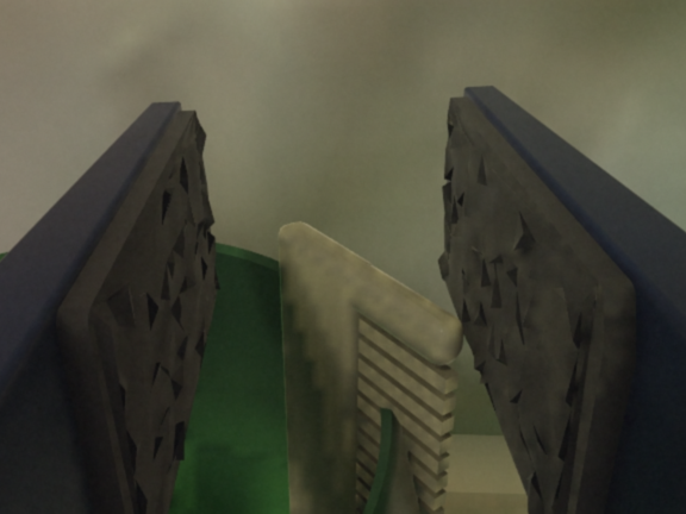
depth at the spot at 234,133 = 0.161m
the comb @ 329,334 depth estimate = 0.086m
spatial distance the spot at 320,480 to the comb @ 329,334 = 0.026m
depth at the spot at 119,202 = 0.059m
